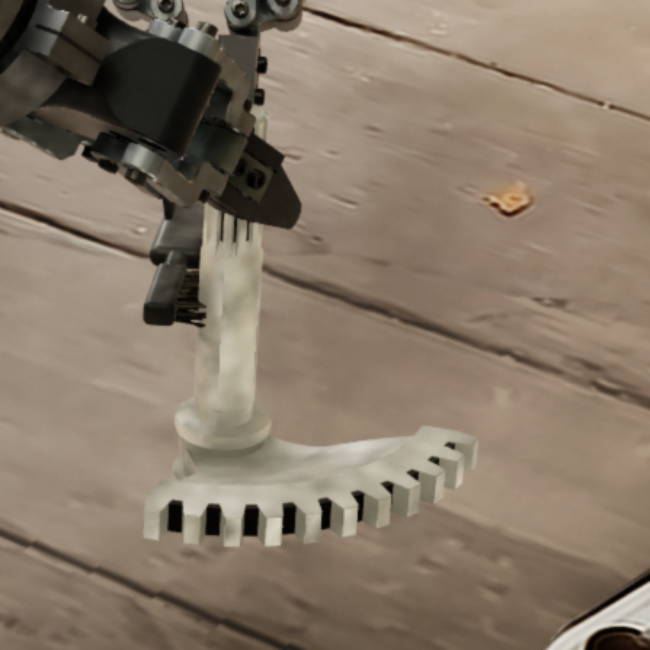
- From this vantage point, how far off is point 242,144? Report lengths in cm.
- 74.3 cm
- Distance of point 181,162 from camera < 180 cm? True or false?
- true
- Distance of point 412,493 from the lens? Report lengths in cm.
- 78.2 cm
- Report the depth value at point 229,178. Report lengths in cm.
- 76.4 cm
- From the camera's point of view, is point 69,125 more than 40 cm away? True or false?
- true
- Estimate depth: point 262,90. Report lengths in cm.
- 88.4 cm
